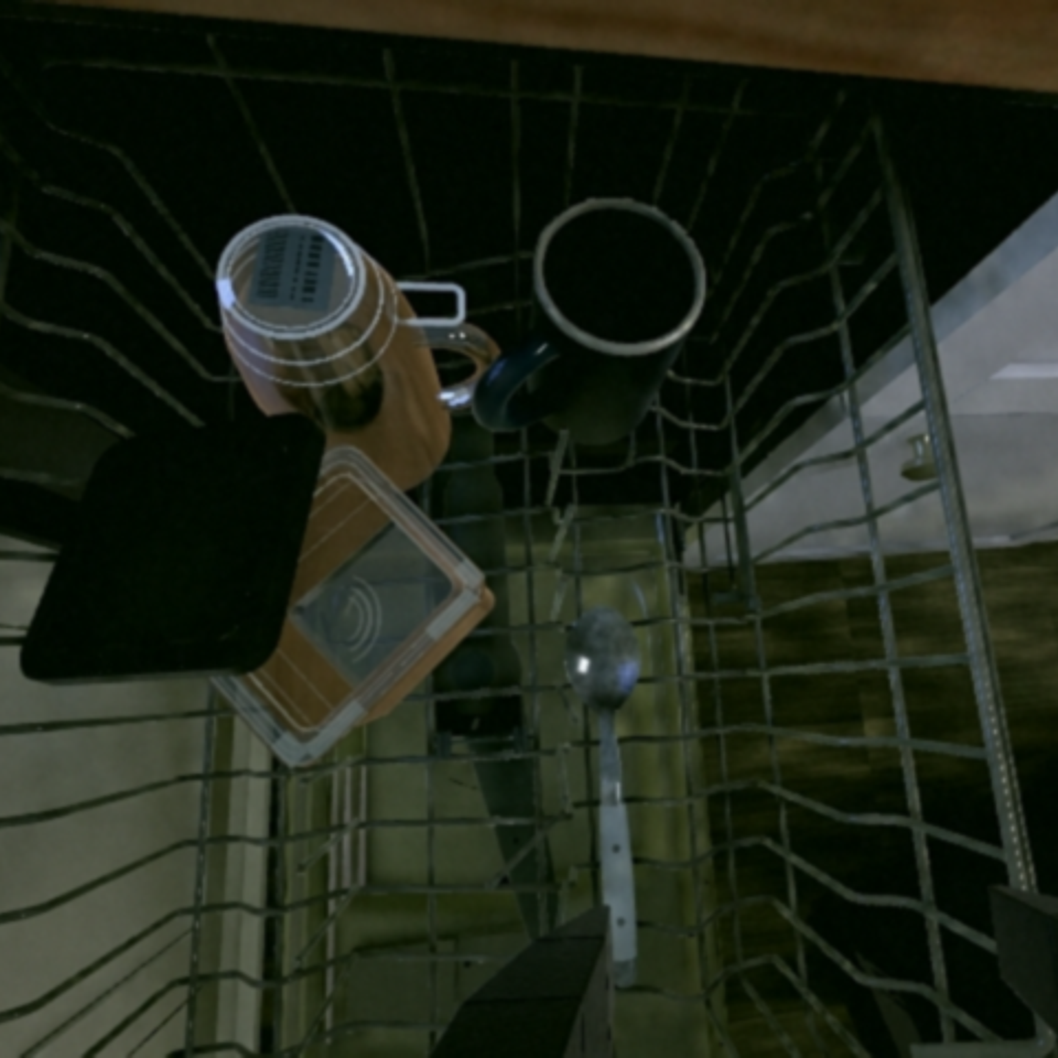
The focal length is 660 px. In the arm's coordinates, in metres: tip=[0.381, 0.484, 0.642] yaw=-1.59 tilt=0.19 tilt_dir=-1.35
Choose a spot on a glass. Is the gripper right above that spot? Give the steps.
Glass: pixel (349, 358)
Spot straight below the gripper: (569, 734)
Error right in the picture: about -0.114 m
Error up in the picture: about 0.174 m
Picture right, in the arm's axes = (cos(yaw), sin(yaw)) = (cos(-1.59), sin(-1.59)) = (-0.019, -1.000)
Picture up, in the arm's axes = (-sin(yaw), cos(yaw)) = (1.000, -0.019)
Move = error right * picture right + error up * picture up = -0.114 * (-0.019, -1.000) + 0.174 * (1.000, -0.019) = (0.176, 0.111) m
Target = tip + move = (0.381, 0.484) + (0.176, 0.111) = (0.557, 0.595) m
Distance to move = sqrt(0.176^2 + 0.111^2) = 0.208 m
Lined up (within 0.02 m)? 0.208 >= 0.02, so no
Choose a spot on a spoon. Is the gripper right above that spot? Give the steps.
Spoon: pixel (602, 682)
Spot straight below the gripper: (569, 734)
Error right in the picture: about -0.008 m (measured in the arm's xy plane; from this camera angle, the point appears right of the landing spot)
Error up in the picture: about 0.054 m
Picture right, in the arm's axes = (cos(yaw), sin(yaw)) = (cos(-1.59), sin(-1.59)) = (-0.019, -1.000)
Picture up, in the arm's axes = (-sin(yaw), cos(yaw)) = (1.000, -0.019)
Move = error right * picture right + error up * picture up = -0.008 * (-0.019, -1.000) + 0.054 * (1.000, -0.019) = (0.054, 0.007) m
Target = tip + move = (0.381, 0.484) + (0.054, 0.007) = (0.435, 0.491) m
Distance to move = sqrt(0.054^2 + 0.007^2) = 0.054 m
Lined up (within 0.02 m)? 0.054 >= 0.02, so no
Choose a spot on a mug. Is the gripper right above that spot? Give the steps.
Mug: pixel (640, 309)
Spot straight below the gripper: (569, 734)
Error right in the picture: about -0.003 m
Error up in the picture: about 0.203 m
Picture right, in the arm's axes = (cos(yaw), sin(yaw)) = (cos(-1.59), sin(-1.59)) = (-0.019, -1.000)
Picture up, in the arm's axes = (-sin(yaw), cos(yaw)) = (1.000, -0.019)
Move = error right * picture right + error up * picture up = -0.003 * (-0.019, -1.000) + 0.203 * (1.000, -0.019) = (0.203, -0.001) m
Target = tip + move = (0.381, 0.484) + (0.203, -0.001) = (0.584, 0.483) m
Distance to move = sqrt(0.203^2 + (-0.001)^2) = 0.203 m
Lined up (within 0.02 m)? 0.203 >= 0.02, so no
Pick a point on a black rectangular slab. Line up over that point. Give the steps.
Black rectangular slab: pixel (146, 534)
Spot straight below the gripper: (569, 734)
Error right in the picture: about -0.191 m
Error up in the picture: about 0.116 m
Picture right, in the arm's axes = (cos(yaw), sin(yaw)) = (cos(-1.59), sin(-1.59)) = (-0.019, -1.000)
Picture up, in the arm's axes = (-sin(yaw), cos(yaw)) = (1.000, -0.019)
Move = error right * picture right + error up * picture up = -0.191 * (-0.019, -1.000) + 0.116 * (1.000, -0.019) = (0.120, 0.189) m
Target = tip + move = (0.381, 0.484) + (0.120, 0.189) = (0.501, 0.673) m
Distance to move = sqrt(0.120^2 + 0.189^2) = 0.224 m
Lined up before moving (within 0.02 m)? 0.224 >= 0.02, so no
